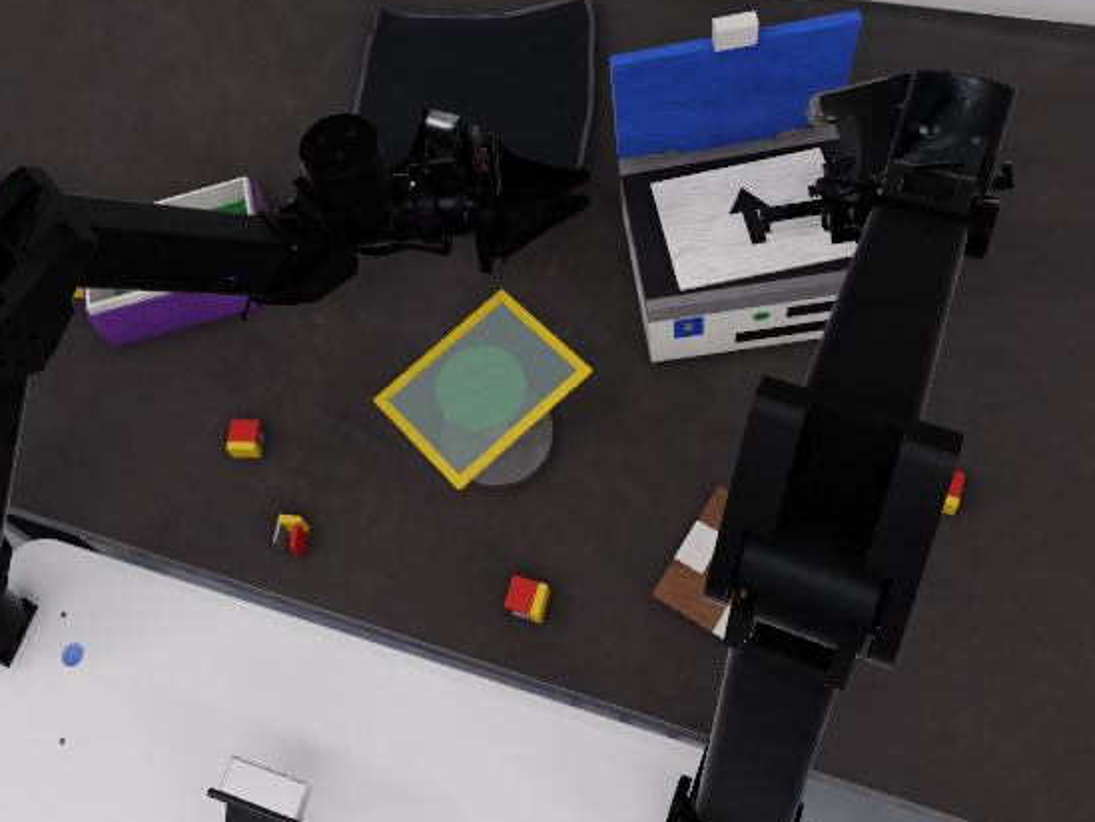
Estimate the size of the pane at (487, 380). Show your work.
Physical size ≈ 13.9 cm
Edges: (417, 444), (546, 328)
Size in pixels = √((546 − 417)² + (444 − 328)²) = 173 px
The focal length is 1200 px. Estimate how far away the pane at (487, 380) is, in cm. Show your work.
Depth = focal length × physical size / size in pixels = 1200 × 13.9 / 173 = 96.4 cm
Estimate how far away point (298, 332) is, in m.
1.133
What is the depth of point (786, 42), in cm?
88.8
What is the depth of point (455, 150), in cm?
101.3
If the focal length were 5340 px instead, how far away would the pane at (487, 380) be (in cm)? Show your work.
Depth = focal length × physical size / size in pixels = 5340 × 13.9 / 173 = 429.1 cm
